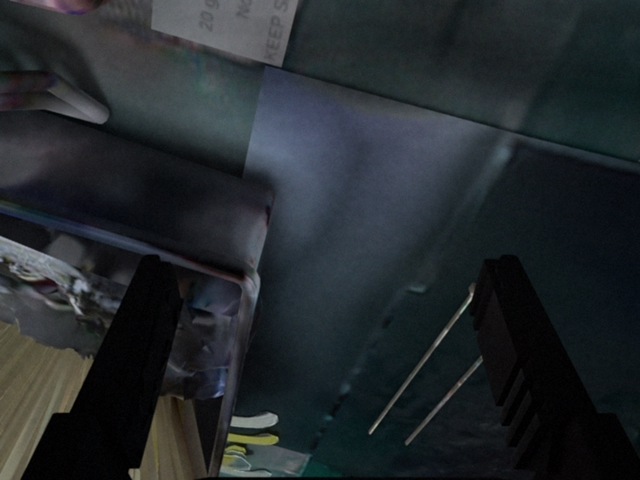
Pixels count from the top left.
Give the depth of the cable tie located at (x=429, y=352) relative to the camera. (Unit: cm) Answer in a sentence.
The cable tie located at (x=429, y=352) has a depth from the camera of 26.9 cm.
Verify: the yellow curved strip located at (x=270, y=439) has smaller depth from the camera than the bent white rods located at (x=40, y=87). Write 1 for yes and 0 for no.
0
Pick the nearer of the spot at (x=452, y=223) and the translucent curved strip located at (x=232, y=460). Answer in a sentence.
Of the spot at (x=452, y=223) and the translucent curved strip located at (x=232, y=460), the camera is closer to the spot at (x=452, y=223).
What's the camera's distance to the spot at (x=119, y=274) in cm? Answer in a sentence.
Relative to the camera, the spot at (x=119, y=274) sits at a depth of 18.2 cm.
